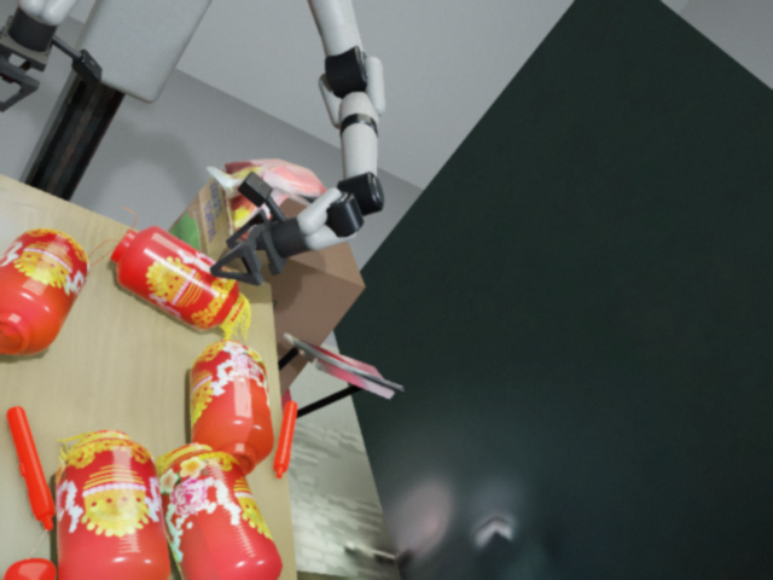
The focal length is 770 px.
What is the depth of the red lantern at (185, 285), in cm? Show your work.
Actual size ≈ 10.4 cm
Edge pixels: (169, 313), (204, 255)
Size in the image = √((204 - 169)² + (313 - 255)²) = 68 px
Depth = focal length · actual size / size in the image = 770 · 10.4 / 68 = 117.8 cm
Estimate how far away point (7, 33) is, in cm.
110.0
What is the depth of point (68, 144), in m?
1.676
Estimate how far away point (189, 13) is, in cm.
142.4
